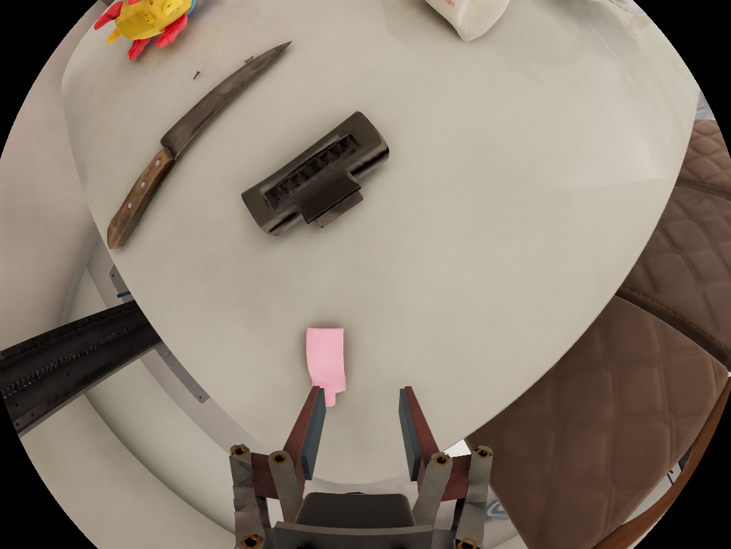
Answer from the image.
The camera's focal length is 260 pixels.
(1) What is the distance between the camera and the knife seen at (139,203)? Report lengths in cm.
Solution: ~17.2 cm
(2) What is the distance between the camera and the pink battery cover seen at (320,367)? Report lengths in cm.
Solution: ~19.4 cm
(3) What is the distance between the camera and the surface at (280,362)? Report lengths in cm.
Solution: ~21.0 cm
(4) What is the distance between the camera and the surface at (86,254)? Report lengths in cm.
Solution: ~94.9 cm
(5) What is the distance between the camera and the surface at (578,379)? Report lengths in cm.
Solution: ~33.1 cm
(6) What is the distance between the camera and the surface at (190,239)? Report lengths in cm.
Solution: ~19.3 cm
